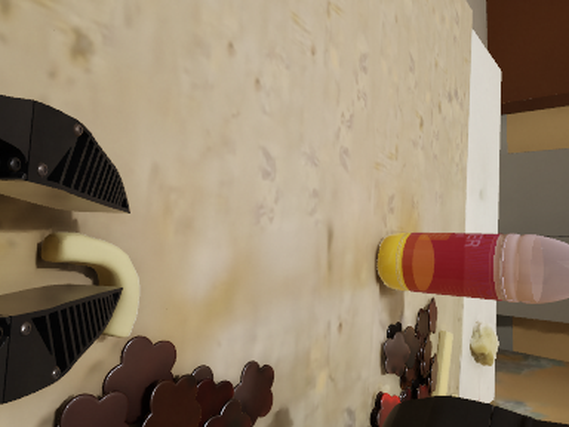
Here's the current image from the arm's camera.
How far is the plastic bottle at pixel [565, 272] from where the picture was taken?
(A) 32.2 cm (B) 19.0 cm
(A)
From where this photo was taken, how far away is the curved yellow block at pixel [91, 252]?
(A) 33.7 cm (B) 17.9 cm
(B)
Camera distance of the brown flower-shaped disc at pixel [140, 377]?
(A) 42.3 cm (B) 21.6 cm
(B)
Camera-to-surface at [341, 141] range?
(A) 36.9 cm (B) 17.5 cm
(A)
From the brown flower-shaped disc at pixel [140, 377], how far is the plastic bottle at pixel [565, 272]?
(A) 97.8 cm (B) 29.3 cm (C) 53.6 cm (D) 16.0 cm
(B)
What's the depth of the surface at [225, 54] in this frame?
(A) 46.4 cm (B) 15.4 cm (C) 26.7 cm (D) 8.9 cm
(C)
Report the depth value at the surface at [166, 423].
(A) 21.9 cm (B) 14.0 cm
(A)
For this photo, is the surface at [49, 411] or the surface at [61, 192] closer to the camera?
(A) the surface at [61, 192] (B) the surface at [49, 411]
(A)
